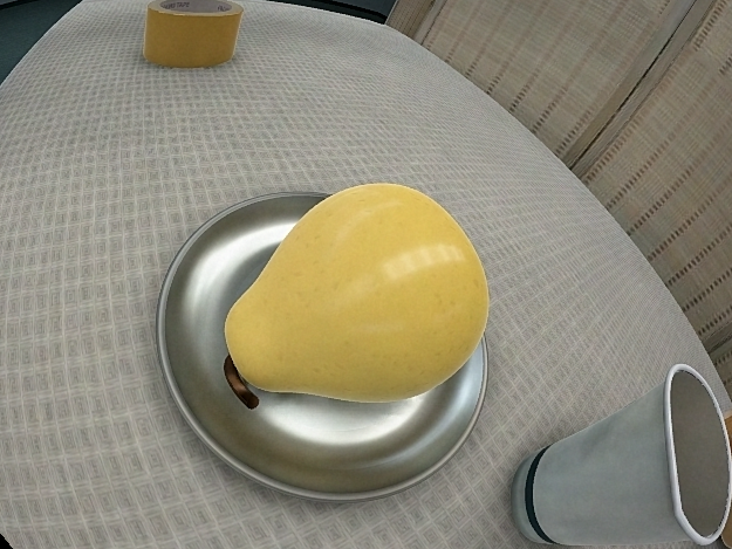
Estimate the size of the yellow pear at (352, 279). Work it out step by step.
True size ≈ 6.3 cm
Edge pixels: (348, 188), (359, 402)
Apparent size = √((359 - 348)² + (402 - 188)²) = 214 px
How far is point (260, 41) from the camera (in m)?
0.335
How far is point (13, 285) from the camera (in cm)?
7.9
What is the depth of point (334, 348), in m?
0.078
